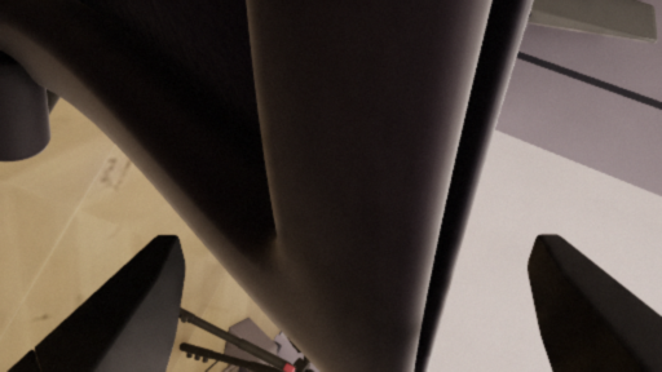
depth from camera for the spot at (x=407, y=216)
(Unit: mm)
81
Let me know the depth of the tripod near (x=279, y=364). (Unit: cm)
168.8
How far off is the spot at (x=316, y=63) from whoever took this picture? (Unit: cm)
7.4
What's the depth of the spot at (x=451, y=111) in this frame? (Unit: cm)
6.8
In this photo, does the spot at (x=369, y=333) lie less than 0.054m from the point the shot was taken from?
No
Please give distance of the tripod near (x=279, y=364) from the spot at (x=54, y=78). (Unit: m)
1.546
